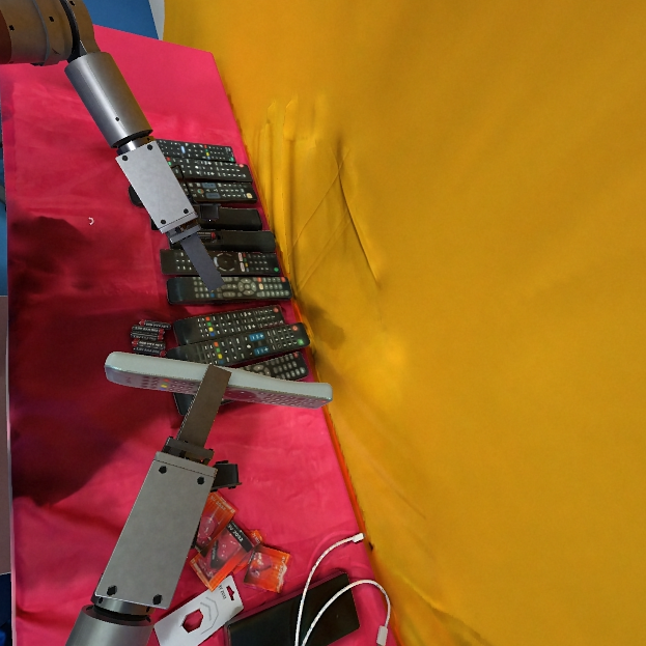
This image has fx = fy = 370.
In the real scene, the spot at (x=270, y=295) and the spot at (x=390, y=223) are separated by two hundred sixty-nine millimetres, point to point.
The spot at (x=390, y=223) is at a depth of four hundred fifty-nine millimetres.
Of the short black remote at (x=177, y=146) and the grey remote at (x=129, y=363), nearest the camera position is the grey remote.
